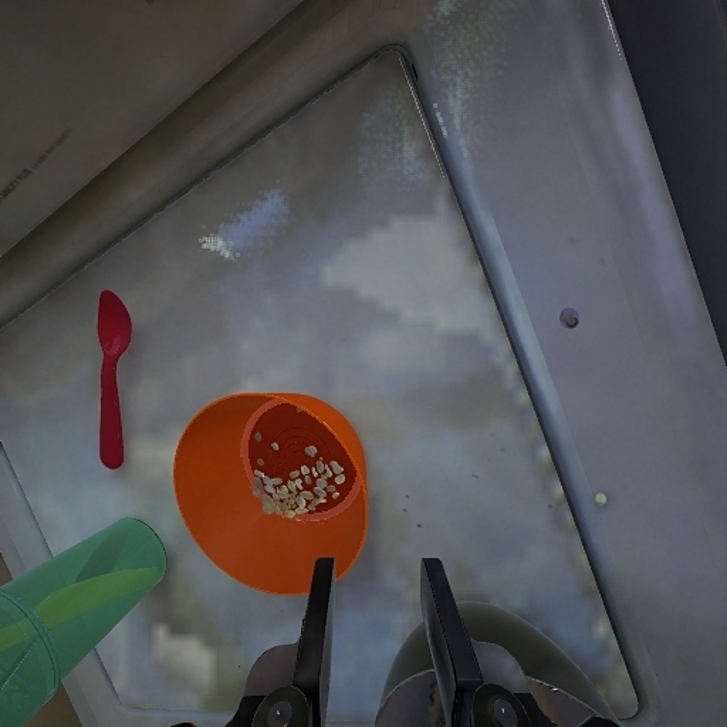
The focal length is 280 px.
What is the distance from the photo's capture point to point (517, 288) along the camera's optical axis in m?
0.15

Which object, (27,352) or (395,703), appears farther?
(27,352)

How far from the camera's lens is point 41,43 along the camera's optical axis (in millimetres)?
132

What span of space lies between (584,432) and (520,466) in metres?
0.04

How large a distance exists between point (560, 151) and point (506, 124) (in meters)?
0.03

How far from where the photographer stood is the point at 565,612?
0.17 metres

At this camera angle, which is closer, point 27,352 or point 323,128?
point 323,128

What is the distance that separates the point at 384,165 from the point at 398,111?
28 mm

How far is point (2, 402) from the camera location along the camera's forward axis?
0.29 metres

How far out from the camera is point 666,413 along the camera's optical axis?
0.15 metres

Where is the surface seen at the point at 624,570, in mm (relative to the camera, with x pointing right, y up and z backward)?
(153, -122, -163)

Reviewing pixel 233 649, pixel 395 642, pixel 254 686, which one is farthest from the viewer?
pixel 233 649

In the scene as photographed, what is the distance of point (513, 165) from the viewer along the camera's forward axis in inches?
5.79

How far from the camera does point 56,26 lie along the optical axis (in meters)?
0.13

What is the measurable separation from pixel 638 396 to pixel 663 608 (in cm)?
12.7

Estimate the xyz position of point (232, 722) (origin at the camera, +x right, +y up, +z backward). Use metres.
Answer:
(-0.029, -0.080, -0.062)

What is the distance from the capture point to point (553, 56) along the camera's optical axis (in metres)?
0.14

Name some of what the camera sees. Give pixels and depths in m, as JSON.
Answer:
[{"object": "orange bowl", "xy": [227, 429], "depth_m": 0.189}, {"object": "red spoon", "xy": [110, 308], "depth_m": 0.218}, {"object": "green plastic cup", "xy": [90, 602], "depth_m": 0.191}, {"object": "oats", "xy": [305, 494], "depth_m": 0.197}]
